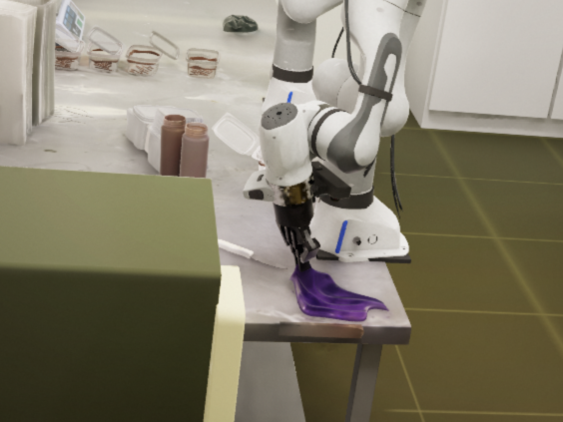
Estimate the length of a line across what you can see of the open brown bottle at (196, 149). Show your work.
Real size ≈ 5.8 cm
Edge pixels: (181, 148), (208, 150)
Apparent size = √((208 − 181)² + (150 − 148)²) = 27 px
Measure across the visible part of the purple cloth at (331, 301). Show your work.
Real size ≈ 17.3 cm
Edge pixels: (289, 279), (365, 319)
Apparent size = √((365 − 289)² + (319 − 279)²) = 86 px
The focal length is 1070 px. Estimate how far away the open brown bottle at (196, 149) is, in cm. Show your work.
Distance = focal length × real size / apparent size = 1070 × 5.8 / 27 = 229.9 cm
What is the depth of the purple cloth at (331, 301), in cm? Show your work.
Distance = focal length × real size / apparent size = 1070 × 17.3 / 86 = 215.2 cm
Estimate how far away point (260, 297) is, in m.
2.062
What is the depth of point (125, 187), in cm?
134.2
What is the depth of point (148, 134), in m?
2.613
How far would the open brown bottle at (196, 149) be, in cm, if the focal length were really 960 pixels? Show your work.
Distance = focal length × real size / apparent size = 960 × 5.8 / 27 = 206.2 cm
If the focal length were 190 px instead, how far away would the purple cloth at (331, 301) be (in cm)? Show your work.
Distance = focal length × real size / apparent size = 190 × 17.3 / 86 = 38.2 cm
